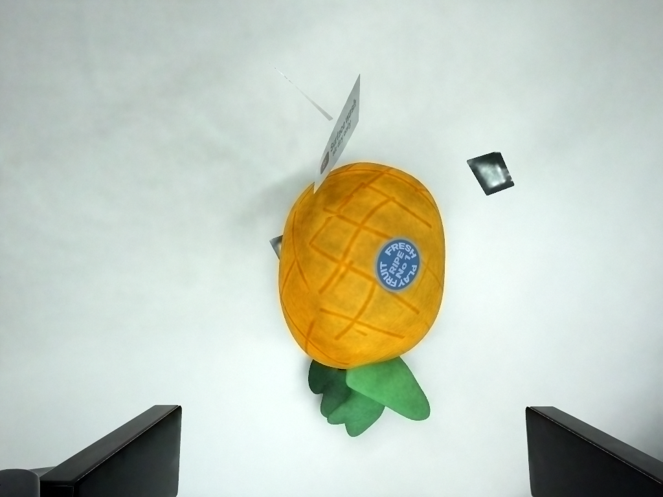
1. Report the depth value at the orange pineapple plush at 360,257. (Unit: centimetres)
13.5 cm
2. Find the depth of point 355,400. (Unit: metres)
0.183 m
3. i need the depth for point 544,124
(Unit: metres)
0.223 m
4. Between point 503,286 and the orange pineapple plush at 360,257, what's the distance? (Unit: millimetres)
131 mm
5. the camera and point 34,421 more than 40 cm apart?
No
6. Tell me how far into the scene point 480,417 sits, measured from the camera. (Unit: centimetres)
21.7 cm
